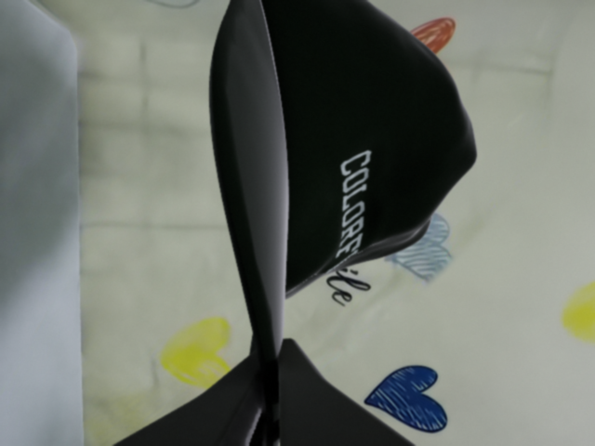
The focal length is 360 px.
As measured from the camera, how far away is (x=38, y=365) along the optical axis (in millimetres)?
302

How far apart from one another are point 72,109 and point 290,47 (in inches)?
12.41

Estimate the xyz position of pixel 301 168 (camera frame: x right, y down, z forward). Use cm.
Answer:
(0.2, -2.1, 13.9)

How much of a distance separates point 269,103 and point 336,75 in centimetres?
4.4

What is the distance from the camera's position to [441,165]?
0.175 meters

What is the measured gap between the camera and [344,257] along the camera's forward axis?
18.6 cm

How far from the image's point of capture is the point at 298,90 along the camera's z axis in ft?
0.430

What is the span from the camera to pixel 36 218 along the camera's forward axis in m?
0.302

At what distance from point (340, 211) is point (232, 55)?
0.096 m

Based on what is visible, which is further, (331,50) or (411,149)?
(411,149)

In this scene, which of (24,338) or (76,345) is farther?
(76,345)

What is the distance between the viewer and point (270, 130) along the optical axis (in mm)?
98

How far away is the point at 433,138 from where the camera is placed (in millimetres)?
166

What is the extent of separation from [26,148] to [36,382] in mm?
193

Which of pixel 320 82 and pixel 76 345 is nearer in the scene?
pixel 320 82

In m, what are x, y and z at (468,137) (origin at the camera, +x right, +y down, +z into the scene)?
(0.086, -0.043, 0.181)

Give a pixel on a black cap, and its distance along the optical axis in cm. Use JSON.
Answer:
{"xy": [368, 97], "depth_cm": 14.3}

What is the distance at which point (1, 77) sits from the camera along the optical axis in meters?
0.268
